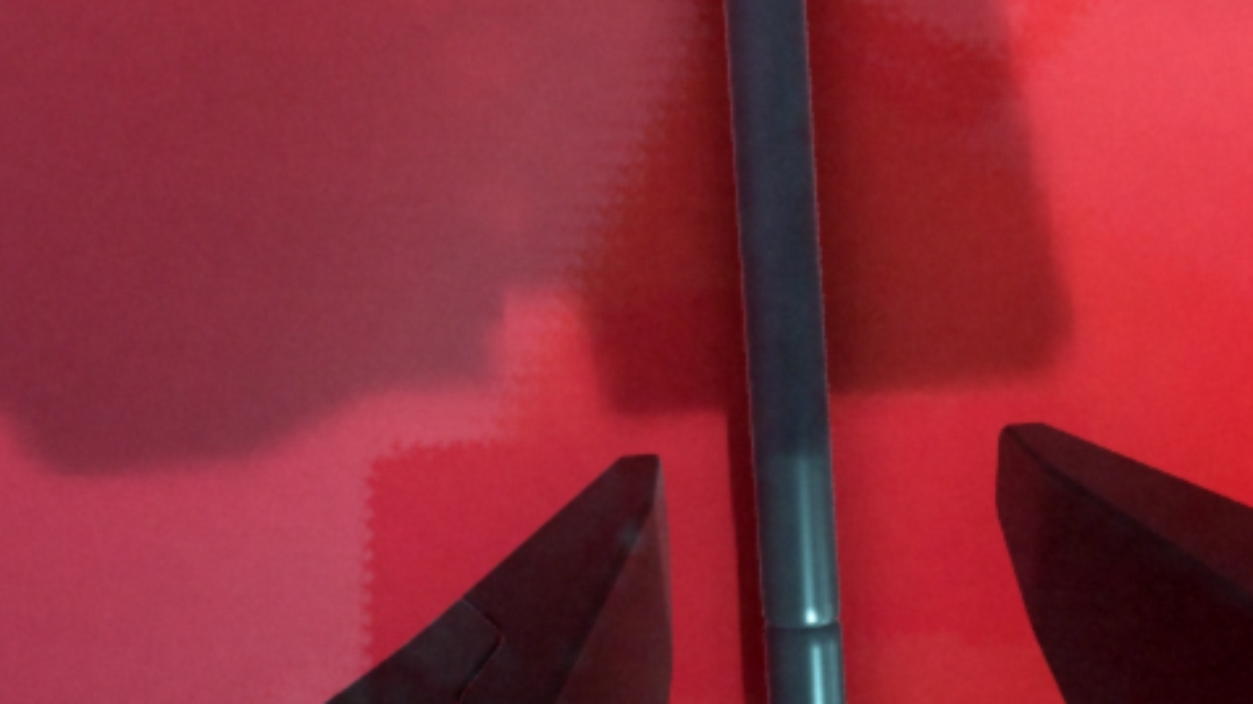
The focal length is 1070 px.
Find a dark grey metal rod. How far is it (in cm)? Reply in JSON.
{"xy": [789, 440], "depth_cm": 14.5}
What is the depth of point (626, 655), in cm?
8.1
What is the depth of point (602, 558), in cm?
8.1
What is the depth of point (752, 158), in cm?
14.3
